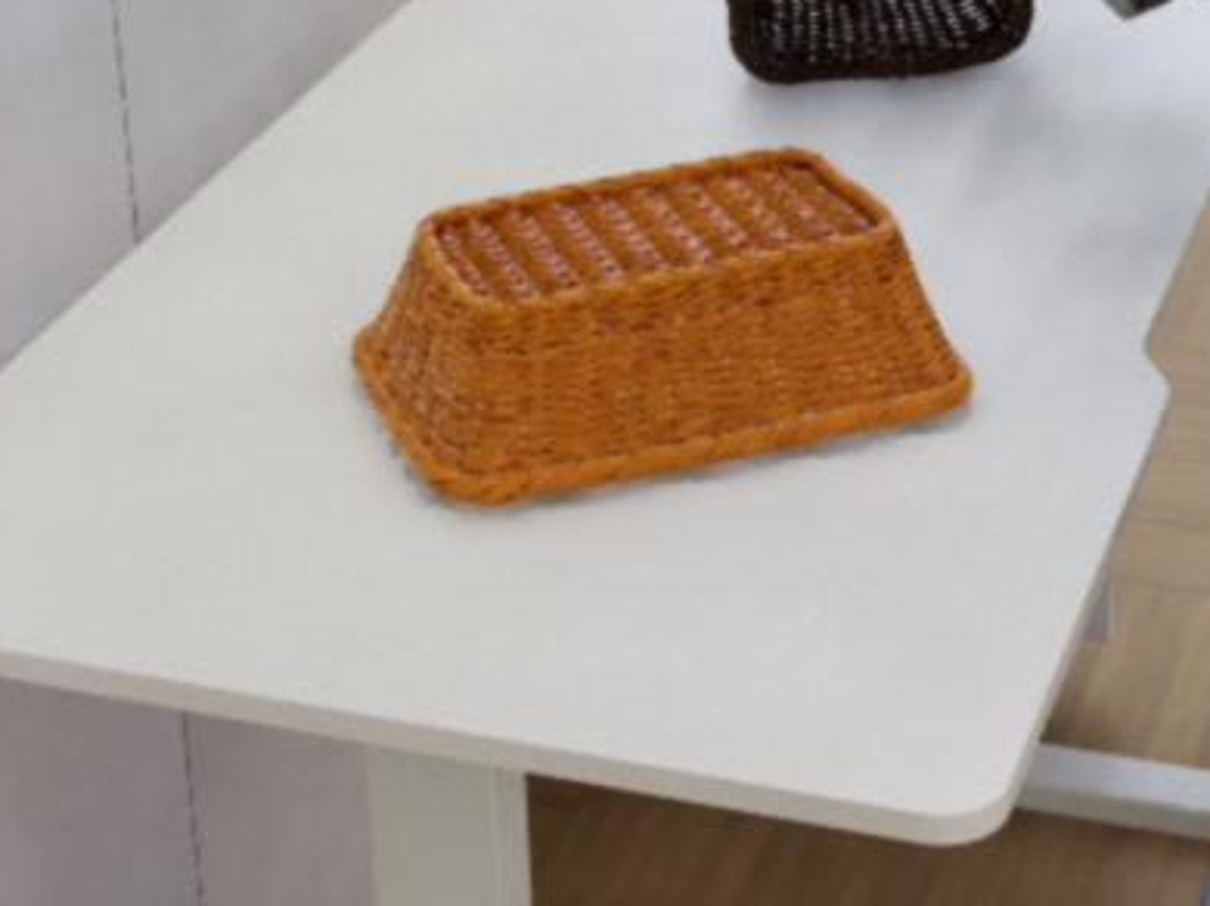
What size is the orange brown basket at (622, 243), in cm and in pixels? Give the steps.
Physical span ~ 29.4 cm
Edges: (360, 379), (915, 268)
Apparent span = sqrt((915 - 360)**2 + (379 - 268)**2) = 566 px
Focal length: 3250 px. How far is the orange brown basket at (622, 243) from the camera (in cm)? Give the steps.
Depth = focal length * physical span / apparent span = 3250 * 29.4 / 566 = 168.8 cm
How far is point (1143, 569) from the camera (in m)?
2.952
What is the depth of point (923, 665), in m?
1.450
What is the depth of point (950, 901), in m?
2.516
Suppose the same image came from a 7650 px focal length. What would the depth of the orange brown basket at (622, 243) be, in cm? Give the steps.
Depth = focal length * physical span / apparent span = 7650 * 29.4 / 566 = 397.4 cm
